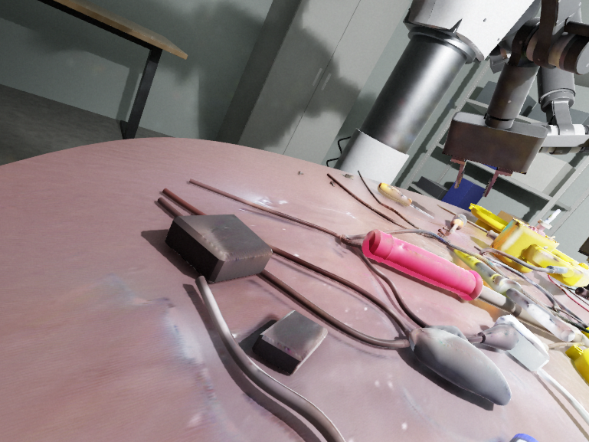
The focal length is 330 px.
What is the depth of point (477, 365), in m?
0.21
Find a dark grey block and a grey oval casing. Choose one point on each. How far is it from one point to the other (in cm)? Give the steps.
Dark grey block: pixel (208, 251), depth: about 19.3 cm
Grey oval casing: pixel (449, 362), depth: about 20.9 cm
Offset across the image: about 16.6 cm
Depth offset = 20.9 - 19.3 = 1.6 cm
Straight-line distance = sqrt(offset across the image^2 + depth offset^2) = sqrt(16.6^2 + 1.6^2) = 16.7 cm
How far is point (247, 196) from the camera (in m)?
0.35
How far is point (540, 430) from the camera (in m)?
0.22
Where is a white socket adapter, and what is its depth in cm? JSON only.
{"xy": [536, 357], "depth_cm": 28.3}
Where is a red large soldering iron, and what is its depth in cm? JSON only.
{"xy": [433, 269], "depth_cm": 34.1}
